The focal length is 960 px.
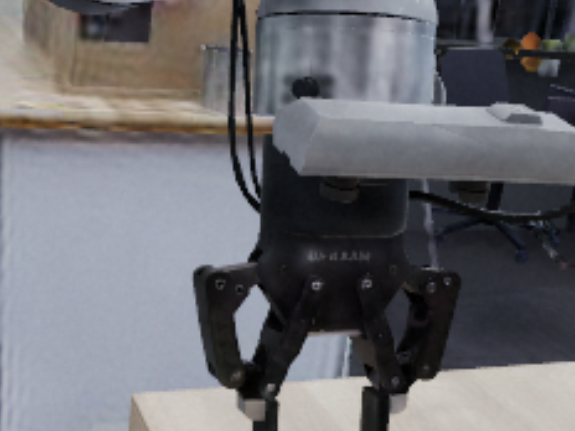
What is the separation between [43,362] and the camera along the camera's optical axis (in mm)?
1962

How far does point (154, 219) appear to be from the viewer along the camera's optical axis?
196.1cm

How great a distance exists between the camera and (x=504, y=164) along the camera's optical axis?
40.6cm

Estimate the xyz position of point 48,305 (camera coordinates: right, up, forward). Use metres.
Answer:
(-0.487, -0.185, 1.929)

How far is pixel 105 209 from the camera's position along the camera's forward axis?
1.92 metres

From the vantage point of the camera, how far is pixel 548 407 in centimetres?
83.2

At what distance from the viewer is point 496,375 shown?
0.89m

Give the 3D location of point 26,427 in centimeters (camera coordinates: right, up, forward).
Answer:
(-55.6, -45.0, 199.0)

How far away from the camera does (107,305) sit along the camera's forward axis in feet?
6.49

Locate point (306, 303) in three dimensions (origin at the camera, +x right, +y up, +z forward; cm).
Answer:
(0.9, -4.4, 47.0)

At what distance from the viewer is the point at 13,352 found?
1.93m

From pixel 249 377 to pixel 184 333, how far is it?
63.60 inches

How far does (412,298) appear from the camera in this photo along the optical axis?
0.52 metres

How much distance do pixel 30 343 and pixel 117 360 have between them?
19.1 centimetres

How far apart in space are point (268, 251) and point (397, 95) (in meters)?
0.10
